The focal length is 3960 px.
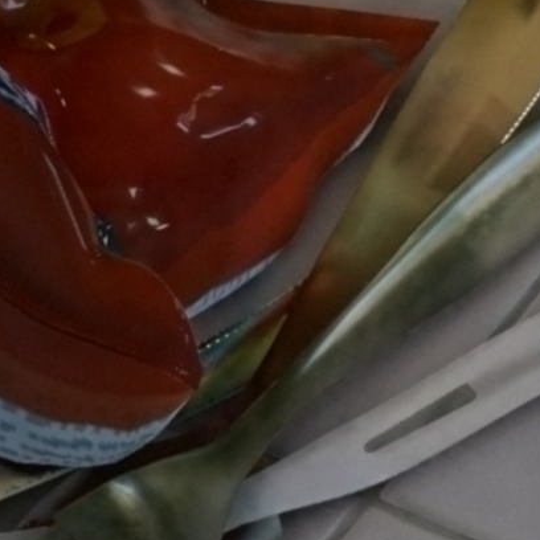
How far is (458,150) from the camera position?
0.675 m

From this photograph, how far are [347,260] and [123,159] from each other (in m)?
0.042

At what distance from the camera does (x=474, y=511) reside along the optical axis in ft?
2.091

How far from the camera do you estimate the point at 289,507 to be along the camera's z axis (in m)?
0.640

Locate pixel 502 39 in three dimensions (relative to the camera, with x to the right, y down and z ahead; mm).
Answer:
(40, -40, 684)

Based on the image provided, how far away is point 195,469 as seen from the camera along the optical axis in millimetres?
631

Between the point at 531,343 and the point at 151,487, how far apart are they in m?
0.070

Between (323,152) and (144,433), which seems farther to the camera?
(323,152)

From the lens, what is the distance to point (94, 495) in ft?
2.037

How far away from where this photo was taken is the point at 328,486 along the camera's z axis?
643mm

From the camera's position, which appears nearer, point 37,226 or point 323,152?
point 37,226

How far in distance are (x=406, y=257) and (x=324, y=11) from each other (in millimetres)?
67

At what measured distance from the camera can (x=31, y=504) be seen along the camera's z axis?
2.192 feet

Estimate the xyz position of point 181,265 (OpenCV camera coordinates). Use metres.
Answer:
(-0.015, -0.001, 0.667)

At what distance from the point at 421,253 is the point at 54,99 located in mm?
67

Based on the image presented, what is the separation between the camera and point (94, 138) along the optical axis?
0.673 m
